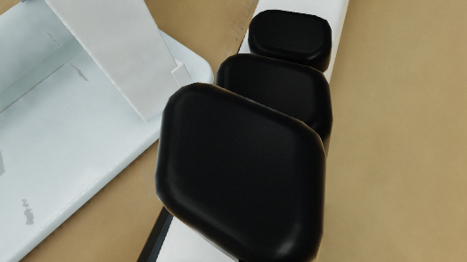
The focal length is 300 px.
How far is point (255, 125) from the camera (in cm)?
8.0
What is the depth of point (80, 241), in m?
0.175
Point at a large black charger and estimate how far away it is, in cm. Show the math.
Location: (243, 164)
Endpoints: (157, 149), (324, 219)
Size in pixels = sqrt((324 - 157)**2 + (219 - 149)**2) = 181 px
Physical size ~ 4.7 cm
Distance from the camera = focal length * physical size / size in pixels = 300 * 4.7 / 181 = 7.8 cm
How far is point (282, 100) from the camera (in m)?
0.109
